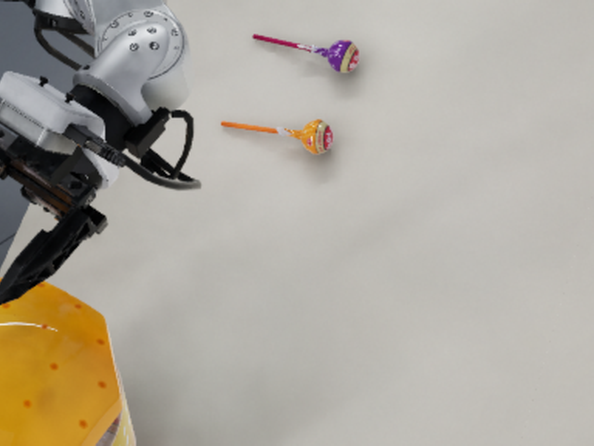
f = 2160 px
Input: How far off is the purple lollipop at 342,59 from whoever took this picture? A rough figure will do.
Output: Approximately 1.7 m.
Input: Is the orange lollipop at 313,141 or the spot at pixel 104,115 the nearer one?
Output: The spot at pixel 104,115, by the look of it.
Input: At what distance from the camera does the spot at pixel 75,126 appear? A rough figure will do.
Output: Around 1.2 m.
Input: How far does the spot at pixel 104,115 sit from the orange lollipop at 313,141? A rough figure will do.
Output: ~0.4 m
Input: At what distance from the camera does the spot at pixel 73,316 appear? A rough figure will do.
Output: That's 1.4 m.
